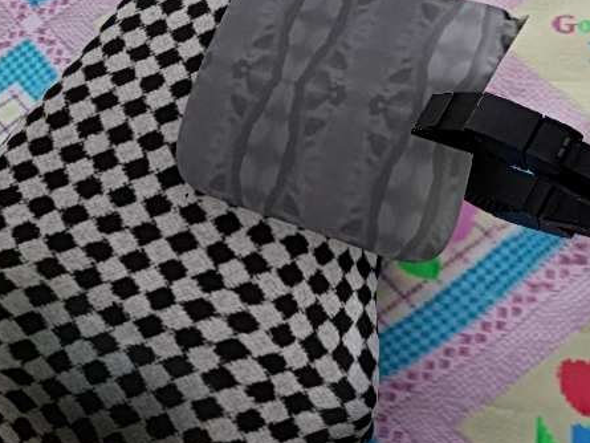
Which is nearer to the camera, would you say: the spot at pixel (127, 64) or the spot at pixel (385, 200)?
The spot at pixel (385, 200).

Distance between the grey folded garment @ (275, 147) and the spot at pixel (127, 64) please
Approximately 13.8 centimeters.

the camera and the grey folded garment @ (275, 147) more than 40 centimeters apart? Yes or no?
Yes.

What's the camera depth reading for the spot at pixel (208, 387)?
Approximately 58.1 centimeters.

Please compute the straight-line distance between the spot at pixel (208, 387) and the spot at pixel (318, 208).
Approximately 13.6 centimeters.

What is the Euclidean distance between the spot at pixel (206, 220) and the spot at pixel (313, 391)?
Approximately 13.6 centimeters.

